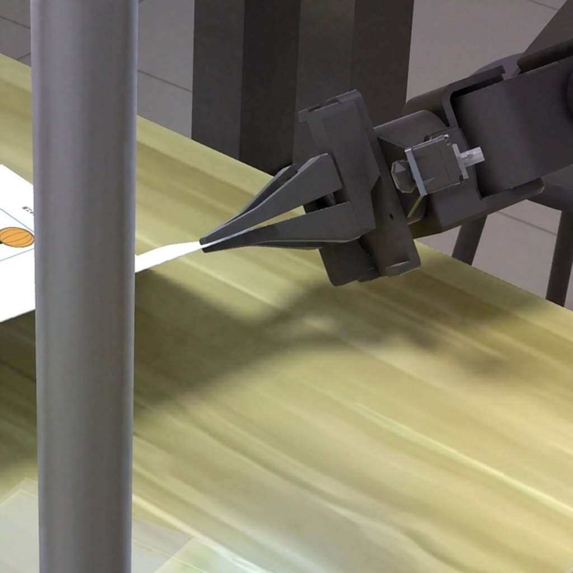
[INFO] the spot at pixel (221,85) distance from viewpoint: 1.6 m
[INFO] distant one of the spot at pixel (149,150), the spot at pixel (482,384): the spot at pixel (149,150)
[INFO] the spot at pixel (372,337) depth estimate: 1.2 m
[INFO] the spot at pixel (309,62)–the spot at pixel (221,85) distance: 0.1 m
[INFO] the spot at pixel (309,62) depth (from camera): 1.5 m
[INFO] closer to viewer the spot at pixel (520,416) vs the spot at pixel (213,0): the spot at pixel (520,416)
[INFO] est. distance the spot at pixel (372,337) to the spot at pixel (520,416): 0.1 m
